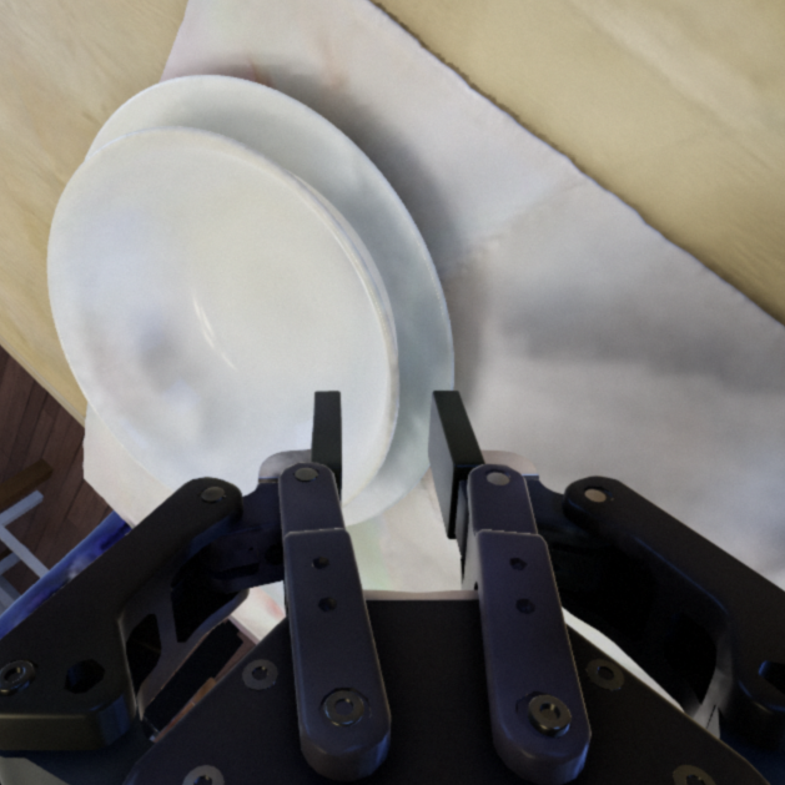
[INFO] nearer to end effector the spot at (627, 361) vs the spot at (393, 90): spot at (627, 361)
[INFO] jaw tip to the spot at (437, 570) distance (inches): 4
